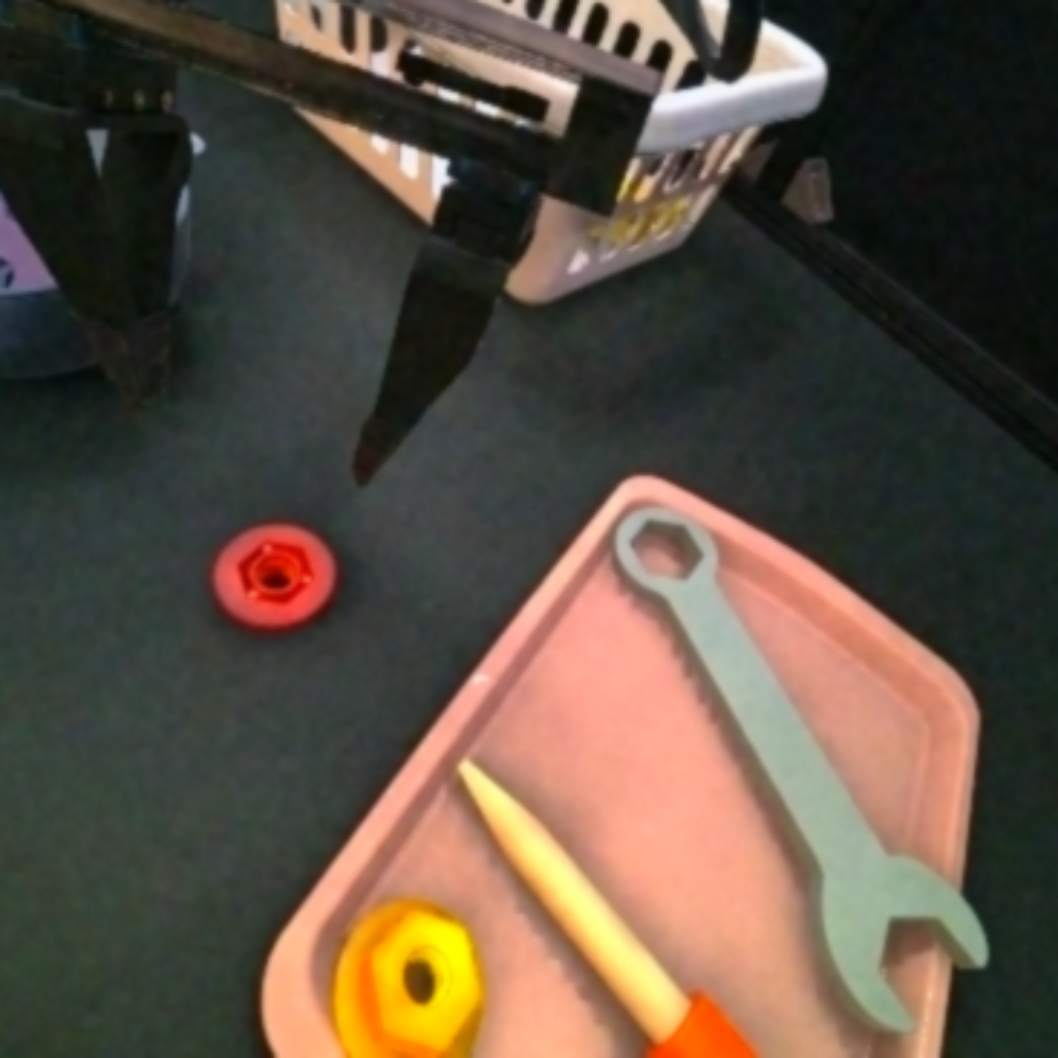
Question: which one is more distant the toy screwdriver or the toy wrench
Answer: The toy wrench is the farther one.

Question: Can you estimate how wide the red ring actually is?
Answer: That'd be about 3.6 cm.

Question: What's the camera depth reading for the toy nut at (x=358, y=981)?
Answer: Maybe 15.5 cm.

